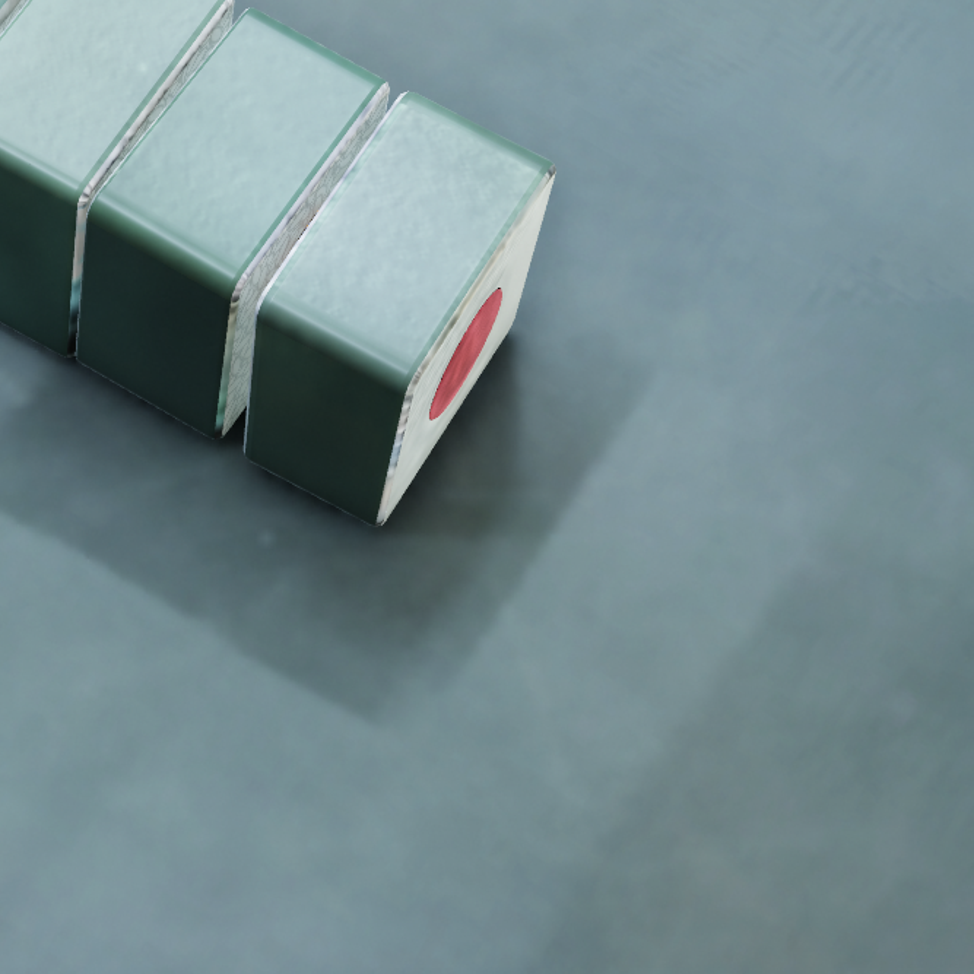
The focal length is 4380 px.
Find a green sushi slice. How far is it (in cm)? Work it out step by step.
Location: (434, 310)
Edges: (279, 476), (499, 136)
Size in the image = sqrt((499 - 279)**2 + (476 - 136)**2) = 405 px
True size ~ 5.1 cm
Distance from the camera = focal length * true size / size in the image = 4380 * 5.1 / 405 = 55.2 cm
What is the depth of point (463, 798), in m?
0.528
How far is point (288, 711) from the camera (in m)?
0.533
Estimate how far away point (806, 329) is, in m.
0.566
